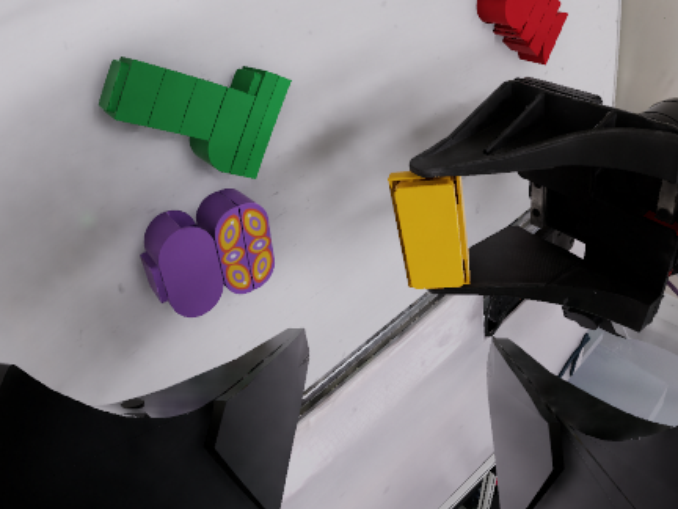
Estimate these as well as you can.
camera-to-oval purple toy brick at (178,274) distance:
29 cm
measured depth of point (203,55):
28 cm
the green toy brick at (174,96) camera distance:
25 cm
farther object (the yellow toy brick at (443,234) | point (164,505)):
the yellow toy brick at (443,234)
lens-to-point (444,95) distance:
41 cm
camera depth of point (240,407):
9 cm
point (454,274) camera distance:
24 cm
